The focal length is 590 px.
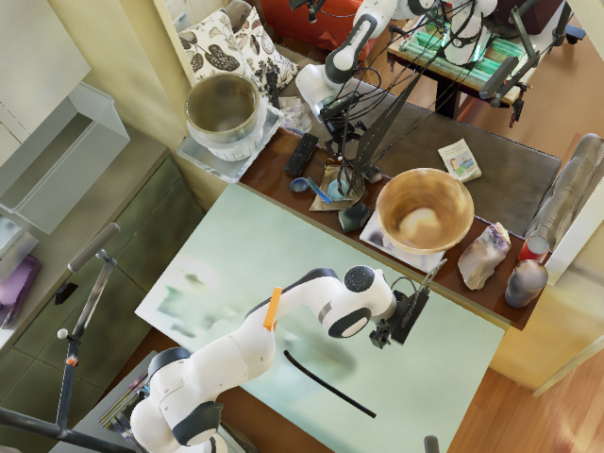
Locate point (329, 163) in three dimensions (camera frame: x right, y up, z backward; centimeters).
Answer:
(9.4, 21.2, -197.5)

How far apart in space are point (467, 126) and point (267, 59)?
1.005 m

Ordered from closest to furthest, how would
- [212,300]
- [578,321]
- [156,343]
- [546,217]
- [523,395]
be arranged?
1. [578,321]
2. [212,300]
3. [546,217]
4. [523,395]
5. [156,343]

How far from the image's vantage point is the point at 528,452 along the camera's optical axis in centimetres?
248.1

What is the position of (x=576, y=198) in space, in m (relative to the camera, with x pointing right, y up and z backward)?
(1.032, 0.105, -2.204)

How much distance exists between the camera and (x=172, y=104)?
193.1 centimetres

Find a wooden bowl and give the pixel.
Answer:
(432, 221)

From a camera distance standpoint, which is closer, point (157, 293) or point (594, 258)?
point (594, 258)

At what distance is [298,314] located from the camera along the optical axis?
1.923 metres

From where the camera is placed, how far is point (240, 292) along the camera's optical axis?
1.984 metres

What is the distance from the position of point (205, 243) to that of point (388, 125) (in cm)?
75.9

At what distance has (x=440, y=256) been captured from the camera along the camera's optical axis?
177.0 centimetres

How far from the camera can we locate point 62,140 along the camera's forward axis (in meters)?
2.370

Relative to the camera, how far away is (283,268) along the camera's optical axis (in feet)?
6.572

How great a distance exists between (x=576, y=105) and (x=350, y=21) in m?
1.349

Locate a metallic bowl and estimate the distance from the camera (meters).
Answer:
(213, 106), 1.986 meters

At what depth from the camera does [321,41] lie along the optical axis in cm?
313.4

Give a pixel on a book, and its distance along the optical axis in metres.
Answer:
[450, 155], 2.635 metres

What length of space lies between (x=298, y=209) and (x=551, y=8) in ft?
5.077

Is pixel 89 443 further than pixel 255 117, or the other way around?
pixel 255 117
